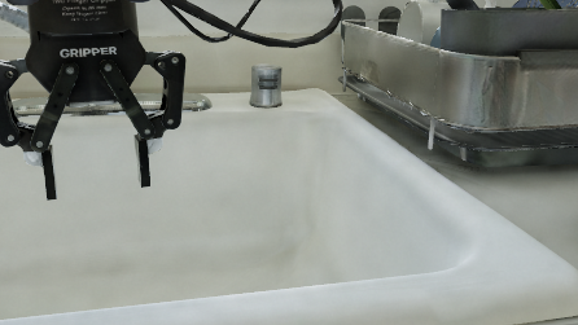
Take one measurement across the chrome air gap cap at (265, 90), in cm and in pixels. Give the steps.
Real size: about 6.1 cm
Edges: (265, 63), (265, 108)
Apparent size = 108 - 63 = 45 px
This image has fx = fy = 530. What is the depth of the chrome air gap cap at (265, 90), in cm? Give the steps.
Depth = focal length * real size / apparent size = 530 * 6.1 / 45 = 71.8 cm
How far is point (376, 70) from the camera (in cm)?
61.7
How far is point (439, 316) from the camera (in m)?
0.279
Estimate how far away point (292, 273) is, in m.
0.660
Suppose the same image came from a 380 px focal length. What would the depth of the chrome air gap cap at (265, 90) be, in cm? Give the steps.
Depth = focal length * real size / apparent size = 380 * 6.1 / 45 = 51.5 cm
